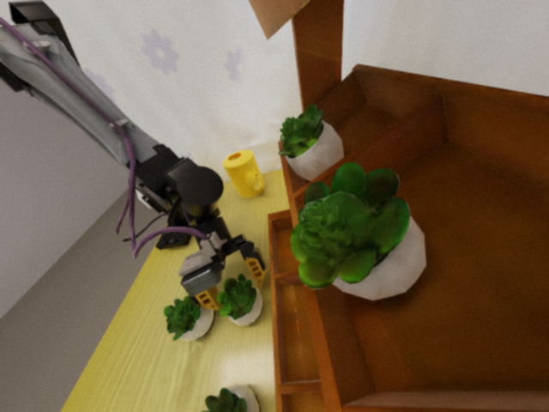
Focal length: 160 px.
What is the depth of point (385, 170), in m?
0.074
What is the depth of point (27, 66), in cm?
19.0
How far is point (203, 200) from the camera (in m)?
0.210
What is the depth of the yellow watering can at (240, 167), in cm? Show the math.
True size ≈ 14.4 cm
Opposite edges: (235, 151), (251, 197)
Size in the image = √((251 - 235)² + (197 - 151)²) = 49 px
Distance = focal length · true size / size in the image = 160 · 14.4 / 49 = 47.0 cm
